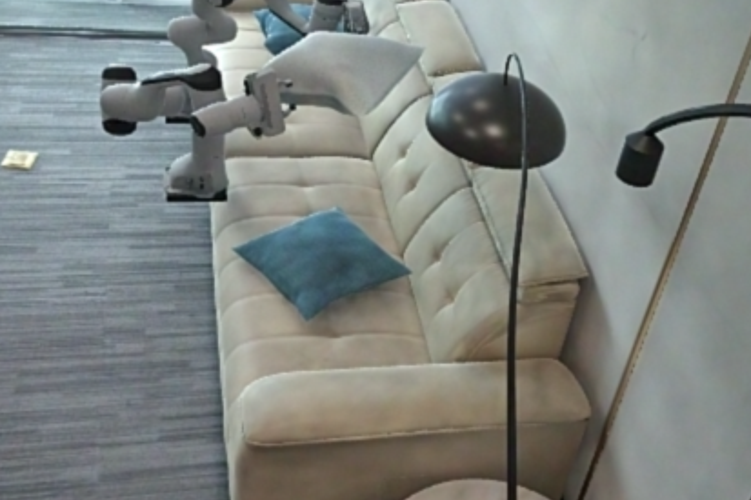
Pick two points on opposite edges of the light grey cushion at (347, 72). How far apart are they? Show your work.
Physical span ≈ 37.4 cm
Endpoints: (271, 60), (397, 81)
Apparent span = √((397 − 271)² + (81 − 60)²) = 128 px
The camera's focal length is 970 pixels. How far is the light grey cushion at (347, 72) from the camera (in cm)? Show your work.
Depth = focal length × physical span ÷ apparent span = 970 × 37.4 ÷ 128 = 283.4 cm
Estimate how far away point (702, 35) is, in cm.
218.7
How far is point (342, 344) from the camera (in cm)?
295.7
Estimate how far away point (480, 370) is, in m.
2.779
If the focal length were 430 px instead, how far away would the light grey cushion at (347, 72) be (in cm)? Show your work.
Depth = focal length × physical span ÷ apparent span = 430 × 37.4 ÷ 128 = 125.6 cm
